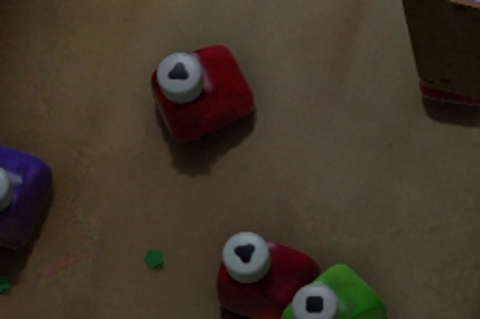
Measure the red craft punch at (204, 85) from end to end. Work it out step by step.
Actual size ~ 3.2 cm
Edge pixels: (158, 109), (241, 68)
Size in the image = sqrt((241 - 158)**2 + (109 - 68)**2) = 93 px
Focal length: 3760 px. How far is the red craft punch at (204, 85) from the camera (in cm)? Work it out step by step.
Distance from the camera = focal length * actual size / size in the image = 3760 * 3.2 / 93 = 129.4 cm
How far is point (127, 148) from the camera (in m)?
1.302
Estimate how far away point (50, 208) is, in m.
1.294
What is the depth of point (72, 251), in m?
1.288
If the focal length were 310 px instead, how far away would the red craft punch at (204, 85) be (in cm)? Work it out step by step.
Distance from the camera = focal length * actual size / size in the image = 310 * 3.2 / 93 = 10.7 cm
